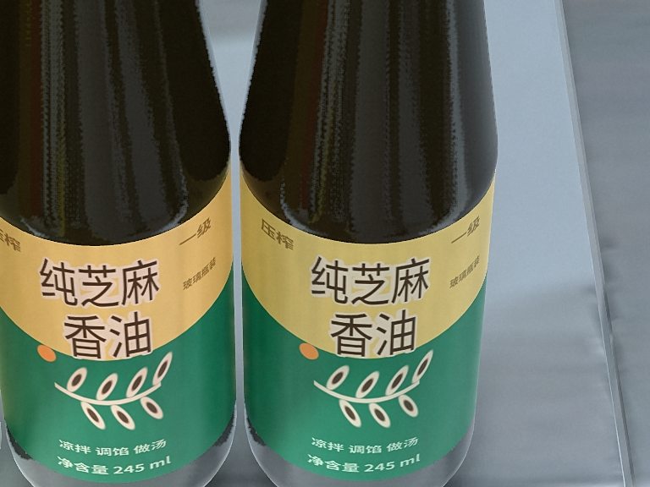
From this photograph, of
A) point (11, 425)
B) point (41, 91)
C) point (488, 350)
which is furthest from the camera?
point (488, 350)

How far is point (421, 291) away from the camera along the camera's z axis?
55.9cm

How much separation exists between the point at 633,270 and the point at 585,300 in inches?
0.93

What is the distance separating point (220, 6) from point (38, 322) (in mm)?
234

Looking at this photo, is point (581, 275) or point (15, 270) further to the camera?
point (581, 275)

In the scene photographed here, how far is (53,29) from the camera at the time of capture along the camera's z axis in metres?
0.508

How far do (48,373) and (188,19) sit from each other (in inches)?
4.16

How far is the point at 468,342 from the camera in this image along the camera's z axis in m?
0.588

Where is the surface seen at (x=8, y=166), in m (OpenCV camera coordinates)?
(-0.072, -0.018, 0.537)

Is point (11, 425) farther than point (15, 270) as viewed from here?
Yes

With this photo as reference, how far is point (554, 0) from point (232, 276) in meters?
0.255

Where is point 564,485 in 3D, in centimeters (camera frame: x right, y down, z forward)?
(6.4, 6.5, 63.1)

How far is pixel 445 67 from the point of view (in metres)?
0.521

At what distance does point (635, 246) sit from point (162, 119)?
0.219 meters

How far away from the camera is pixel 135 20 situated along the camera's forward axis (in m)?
0.510

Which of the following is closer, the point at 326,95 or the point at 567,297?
the point at 326,95

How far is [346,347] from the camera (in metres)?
0.569

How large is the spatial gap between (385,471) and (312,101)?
0.120 m

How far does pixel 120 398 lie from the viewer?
58.0cm

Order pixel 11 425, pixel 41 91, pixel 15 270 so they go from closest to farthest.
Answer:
pixel 41 91, pixel 15 270, pixel 11 425

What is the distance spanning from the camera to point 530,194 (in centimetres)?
71.2

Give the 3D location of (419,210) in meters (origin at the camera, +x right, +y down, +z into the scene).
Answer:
(0.022, -0.007, 0.540)

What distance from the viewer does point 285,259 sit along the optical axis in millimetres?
557
